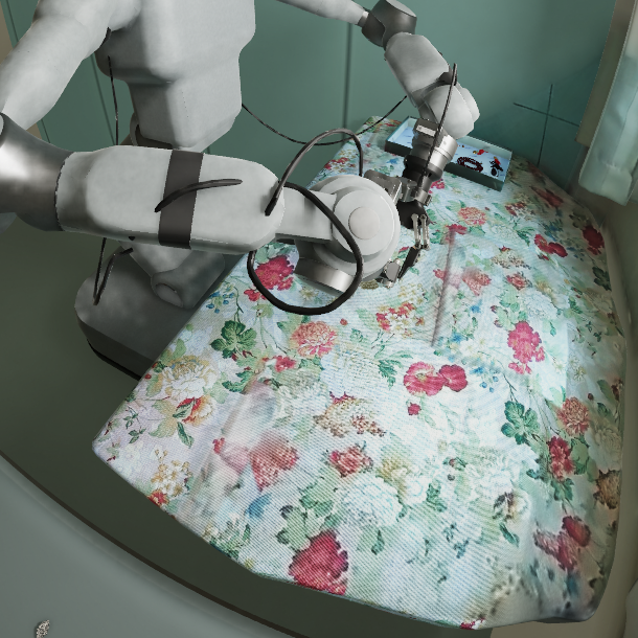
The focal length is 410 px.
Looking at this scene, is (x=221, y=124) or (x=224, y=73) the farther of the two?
(x=221, y=124)

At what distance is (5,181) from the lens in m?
0.242

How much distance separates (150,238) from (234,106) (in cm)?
59.6

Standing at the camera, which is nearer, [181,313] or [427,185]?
[427,185]

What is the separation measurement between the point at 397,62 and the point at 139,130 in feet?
1.693

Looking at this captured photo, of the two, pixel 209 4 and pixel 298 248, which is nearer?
pixel 298 248

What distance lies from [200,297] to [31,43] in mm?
896

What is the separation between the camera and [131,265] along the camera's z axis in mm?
1249

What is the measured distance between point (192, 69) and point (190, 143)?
0.149 meters

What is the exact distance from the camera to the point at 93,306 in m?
1.142

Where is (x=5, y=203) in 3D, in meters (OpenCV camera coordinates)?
(-0.246, -0.089, 0.251)

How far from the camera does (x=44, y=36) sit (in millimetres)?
312

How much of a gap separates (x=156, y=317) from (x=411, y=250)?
0.786 m

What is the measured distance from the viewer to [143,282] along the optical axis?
1.203m

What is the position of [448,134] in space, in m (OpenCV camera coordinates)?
(0.209, -0.289, 0.590)

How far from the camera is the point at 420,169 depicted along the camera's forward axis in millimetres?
610

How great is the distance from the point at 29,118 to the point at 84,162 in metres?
0.173

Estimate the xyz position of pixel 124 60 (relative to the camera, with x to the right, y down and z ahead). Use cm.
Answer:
(-30.9, -41.9, 52.5)

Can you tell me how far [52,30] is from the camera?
0.320 m

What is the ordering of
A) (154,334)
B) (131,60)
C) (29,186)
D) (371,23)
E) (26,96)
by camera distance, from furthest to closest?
(154,334)
(371,23)
(131,60)
(26,96)
(29,186)

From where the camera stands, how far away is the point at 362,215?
1.035 feet

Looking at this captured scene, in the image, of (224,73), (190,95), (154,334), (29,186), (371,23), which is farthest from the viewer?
(154,334)

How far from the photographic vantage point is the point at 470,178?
995 mm
